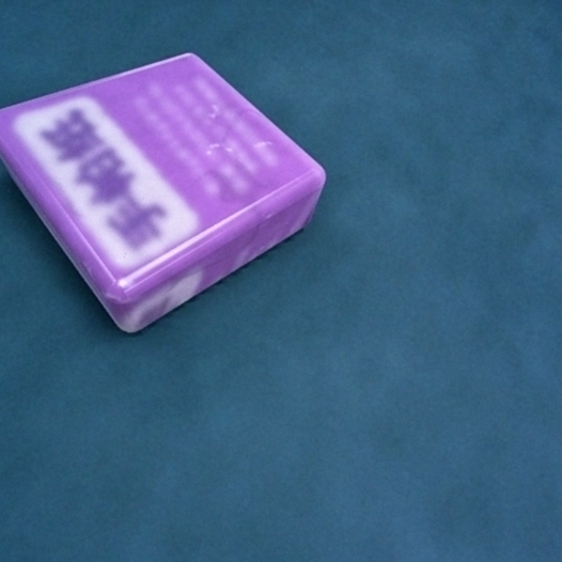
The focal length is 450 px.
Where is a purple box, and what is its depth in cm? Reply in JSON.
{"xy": [174, 221], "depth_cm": 11.1}
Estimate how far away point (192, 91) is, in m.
0.129
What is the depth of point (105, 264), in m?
0.104
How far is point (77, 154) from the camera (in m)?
0.115
